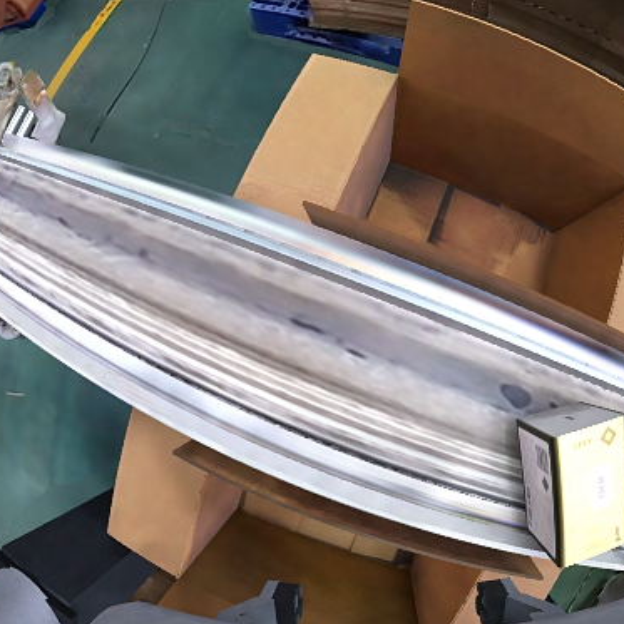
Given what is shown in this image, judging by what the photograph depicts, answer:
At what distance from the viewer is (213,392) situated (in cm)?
35.2

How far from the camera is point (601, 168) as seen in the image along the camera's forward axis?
394 mm

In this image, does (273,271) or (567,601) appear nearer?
(273,271)

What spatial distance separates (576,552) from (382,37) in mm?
1423

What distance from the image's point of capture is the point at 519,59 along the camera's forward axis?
0.324 metres

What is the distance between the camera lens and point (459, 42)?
34.4 centimetres

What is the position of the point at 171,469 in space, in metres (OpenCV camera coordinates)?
(-0.175, 0.186, 0.436)

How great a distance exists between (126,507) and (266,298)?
0.353 metres

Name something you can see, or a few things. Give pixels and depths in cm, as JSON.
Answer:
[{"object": "pale yellow packet", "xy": [581, 470], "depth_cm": 22.4}]

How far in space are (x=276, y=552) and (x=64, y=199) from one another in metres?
0.598

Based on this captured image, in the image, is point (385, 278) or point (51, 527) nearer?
point (385, 278)

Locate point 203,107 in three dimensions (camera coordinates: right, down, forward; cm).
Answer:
(-42.9, -75.0, 131.5)

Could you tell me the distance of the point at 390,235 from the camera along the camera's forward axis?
0.982 feet

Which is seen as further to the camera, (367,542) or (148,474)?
(367,542)

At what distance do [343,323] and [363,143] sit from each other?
22.9 centimetres

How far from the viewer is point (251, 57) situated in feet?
4.290

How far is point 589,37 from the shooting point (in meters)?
0.724

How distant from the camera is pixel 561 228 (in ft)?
2.006
